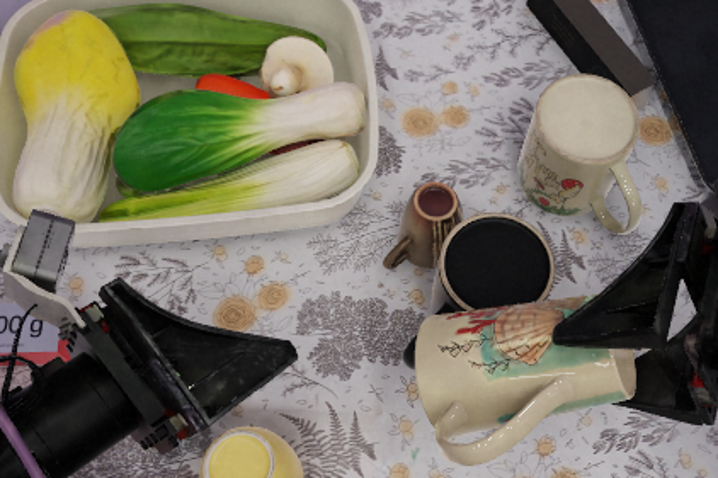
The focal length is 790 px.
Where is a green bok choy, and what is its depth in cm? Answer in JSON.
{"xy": [174, 130], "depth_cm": 73.2}
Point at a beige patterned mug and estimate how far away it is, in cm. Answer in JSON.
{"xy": [499, 352], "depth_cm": 53.9}
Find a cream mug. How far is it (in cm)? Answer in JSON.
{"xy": [581, 155], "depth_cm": 74.1}
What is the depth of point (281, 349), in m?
0.507
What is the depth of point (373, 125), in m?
0.765
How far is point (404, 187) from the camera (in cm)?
83.5
